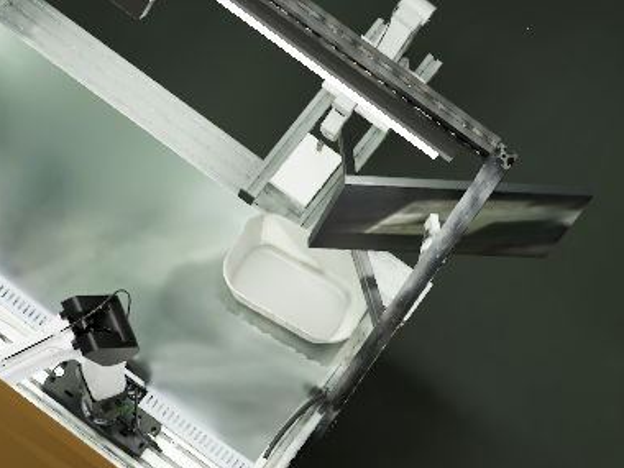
From the viewpoint of this photo, the spot at 319,329 is 4.55 metres away.
The direct distance between the spot at 281,153 and the spot at 18,317 works out to 0.56 metres.
Measured in 3D, the distance from the spot at 235,155 to the spot at 192,169 is 0.08 metres.
Looking through the camera, the spot at 18,317 is about 4.42 metres away.
Judging by eye, the spot at 23,115 is 4.58 metres from the camera.
The z-distance from the camera to the spot at 32,270 is 4.46 metres.
